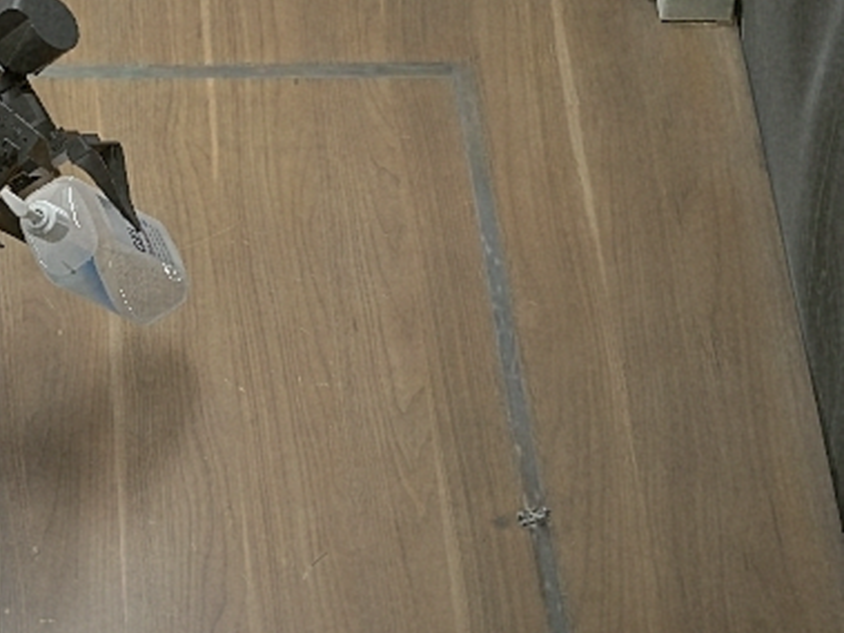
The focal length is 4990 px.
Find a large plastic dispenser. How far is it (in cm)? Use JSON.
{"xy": [136, 284], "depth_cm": 431.3}
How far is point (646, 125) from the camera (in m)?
4.730
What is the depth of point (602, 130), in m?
4.724
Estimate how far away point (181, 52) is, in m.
4.800
